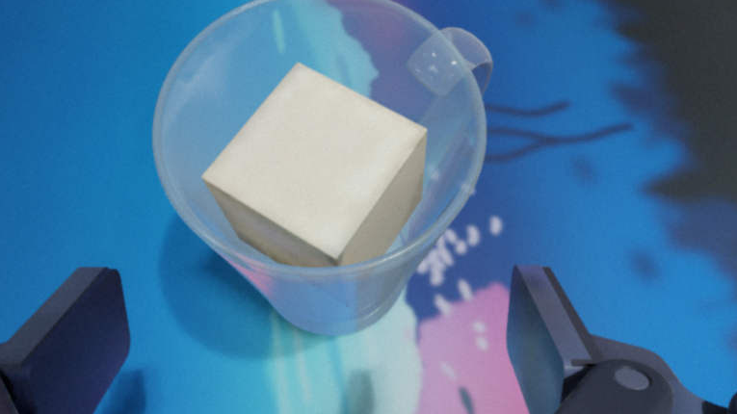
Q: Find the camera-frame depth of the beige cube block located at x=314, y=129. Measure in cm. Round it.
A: Depth: 19 cm.
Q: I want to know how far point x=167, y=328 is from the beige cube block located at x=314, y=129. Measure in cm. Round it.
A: About 13 cm.
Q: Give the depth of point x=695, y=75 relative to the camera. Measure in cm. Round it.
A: 33 cm.
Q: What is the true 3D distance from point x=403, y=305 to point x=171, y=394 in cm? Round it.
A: The distance is about 11 cm.
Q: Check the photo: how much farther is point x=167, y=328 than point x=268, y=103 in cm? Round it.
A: Just about 8 cm.
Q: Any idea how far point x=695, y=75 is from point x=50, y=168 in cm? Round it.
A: The distance is about 34 cm.
